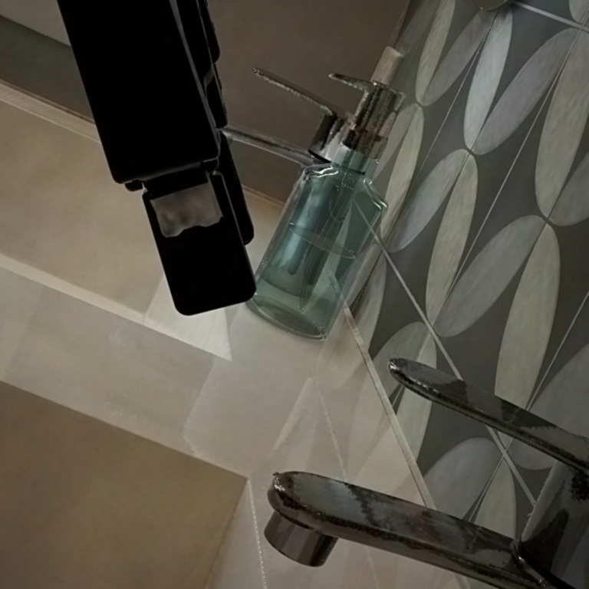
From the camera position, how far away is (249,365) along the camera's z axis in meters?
0.980

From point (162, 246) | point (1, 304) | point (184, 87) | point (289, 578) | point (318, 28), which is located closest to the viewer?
point (184, 87)

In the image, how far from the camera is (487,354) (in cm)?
88.5

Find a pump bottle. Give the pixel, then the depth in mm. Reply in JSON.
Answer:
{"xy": [335, 208], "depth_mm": 1078}

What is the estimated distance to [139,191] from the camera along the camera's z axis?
147.6cm

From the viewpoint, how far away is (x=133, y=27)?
35.9 cm

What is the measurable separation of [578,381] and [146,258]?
0.778m

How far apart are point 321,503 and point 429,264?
614 millimetres

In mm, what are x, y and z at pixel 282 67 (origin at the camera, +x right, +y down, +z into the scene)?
(-13, -240, 1560)

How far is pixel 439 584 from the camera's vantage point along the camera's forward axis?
0.762m

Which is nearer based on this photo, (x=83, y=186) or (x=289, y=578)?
(x=289, y=578)

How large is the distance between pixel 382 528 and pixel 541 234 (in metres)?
0.436

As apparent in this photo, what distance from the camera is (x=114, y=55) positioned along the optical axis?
14.23 inches

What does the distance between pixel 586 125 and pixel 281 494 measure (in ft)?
1.549

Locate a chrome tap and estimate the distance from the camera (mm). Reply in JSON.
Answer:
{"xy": [308, 512], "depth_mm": 471}

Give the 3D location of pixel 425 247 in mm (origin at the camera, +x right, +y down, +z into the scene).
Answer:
(98, -35, 1109)

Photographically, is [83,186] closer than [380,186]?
No

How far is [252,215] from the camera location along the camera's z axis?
4.827ft

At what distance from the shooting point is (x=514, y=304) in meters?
0.874
